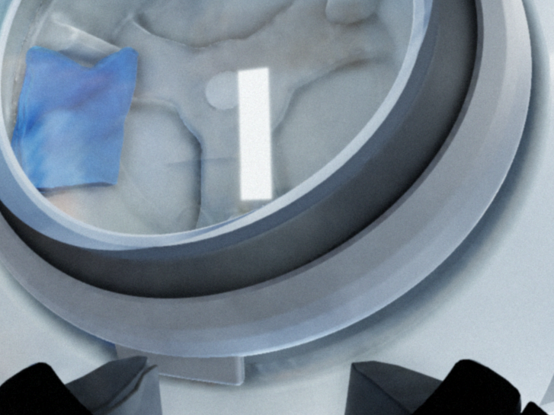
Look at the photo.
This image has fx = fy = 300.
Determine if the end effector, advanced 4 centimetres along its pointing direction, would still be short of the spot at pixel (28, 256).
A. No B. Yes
A. No
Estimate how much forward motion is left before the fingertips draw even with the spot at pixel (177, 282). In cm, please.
1.1 centimetres
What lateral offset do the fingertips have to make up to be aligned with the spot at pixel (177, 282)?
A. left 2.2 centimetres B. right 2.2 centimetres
A. left 2.2 centimetres
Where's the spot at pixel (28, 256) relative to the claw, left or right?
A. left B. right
A. left
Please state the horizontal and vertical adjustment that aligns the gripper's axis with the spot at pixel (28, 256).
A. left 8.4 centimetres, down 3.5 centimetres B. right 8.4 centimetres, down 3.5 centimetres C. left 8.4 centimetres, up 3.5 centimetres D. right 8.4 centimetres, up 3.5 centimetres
C. left 8.4 centimetres, up 3.5 centimetres
